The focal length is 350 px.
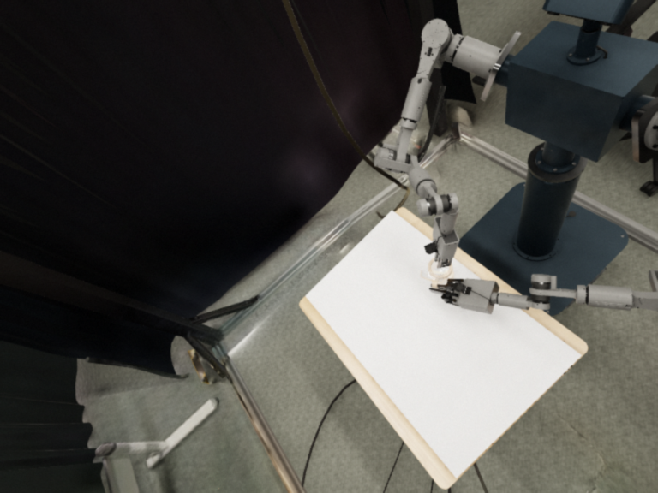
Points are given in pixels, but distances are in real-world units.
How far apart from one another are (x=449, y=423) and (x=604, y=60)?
3.364 feet

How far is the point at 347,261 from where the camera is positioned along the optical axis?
1.440 meters

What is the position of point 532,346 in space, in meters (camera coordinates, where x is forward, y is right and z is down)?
(1.066, 0.622, 0.305)

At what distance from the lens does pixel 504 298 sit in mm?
1016

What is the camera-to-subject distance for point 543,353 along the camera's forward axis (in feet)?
3.438

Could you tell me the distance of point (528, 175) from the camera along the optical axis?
1.187 metres

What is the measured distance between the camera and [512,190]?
69.02 inches

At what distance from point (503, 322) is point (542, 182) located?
46.9 cm

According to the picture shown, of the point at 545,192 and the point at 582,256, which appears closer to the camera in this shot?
the point at 545,192

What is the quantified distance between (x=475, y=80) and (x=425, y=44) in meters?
0.189

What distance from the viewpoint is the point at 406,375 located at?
45.75 inches

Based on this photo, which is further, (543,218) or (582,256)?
(582,256)

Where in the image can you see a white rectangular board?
[396, 327]

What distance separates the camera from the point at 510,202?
1.730 meters

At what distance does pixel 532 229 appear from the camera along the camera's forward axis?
1.386 m

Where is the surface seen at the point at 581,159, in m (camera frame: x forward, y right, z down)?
(1.085, 0.785, -0.271)

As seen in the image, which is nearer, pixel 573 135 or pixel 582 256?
pixel 573 135

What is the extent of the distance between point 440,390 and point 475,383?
0.109m
